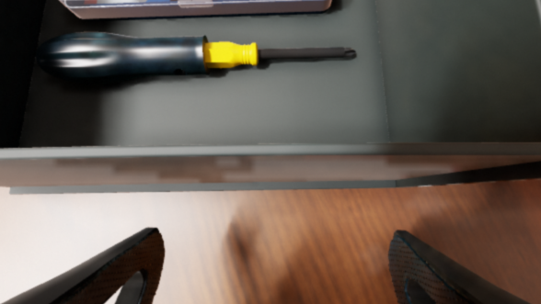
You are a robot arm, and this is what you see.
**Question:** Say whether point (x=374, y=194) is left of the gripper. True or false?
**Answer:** False.

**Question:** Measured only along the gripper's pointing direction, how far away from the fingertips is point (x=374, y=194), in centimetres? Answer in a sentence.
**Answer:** The gripper's remaining advance to be level with point (x=374, y=194) is 3 centimetres.

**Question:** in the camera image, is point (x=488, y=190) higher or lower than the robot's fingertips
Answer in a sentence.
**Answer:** In the camera image, point (x=488, y=190) appears higher than the robot's fingertips.

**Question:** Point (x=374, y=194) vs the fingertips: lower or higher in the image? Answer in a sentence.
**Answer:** Point (x=374, y=194) is higher in the image.

